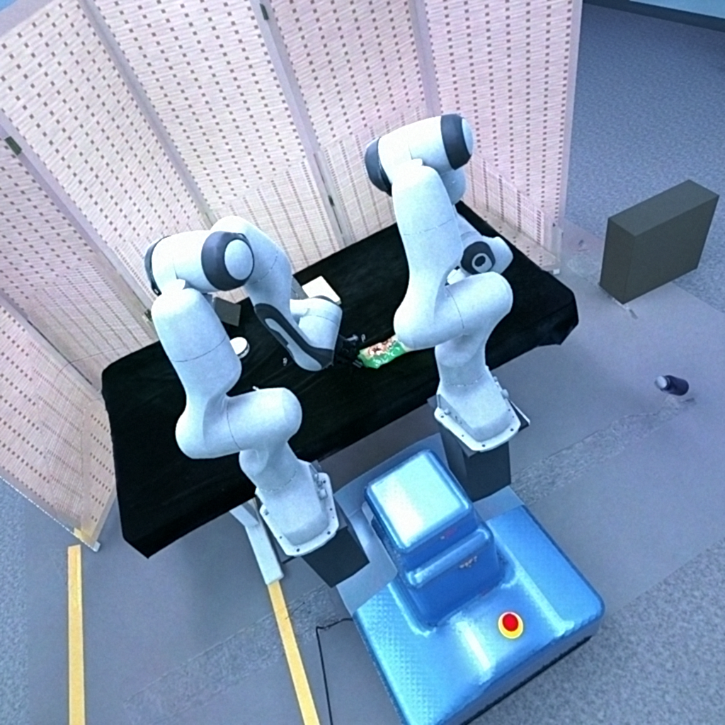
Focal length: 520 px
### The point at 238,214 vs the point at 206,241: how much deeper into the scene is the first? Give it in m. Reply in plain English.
The gap is 1.17 m.

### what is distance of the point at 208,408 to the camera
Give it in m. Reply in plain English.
Maybe 0.96 m.

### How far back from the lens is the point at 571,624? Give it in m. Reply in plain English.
I'd estimate 1.34 m.

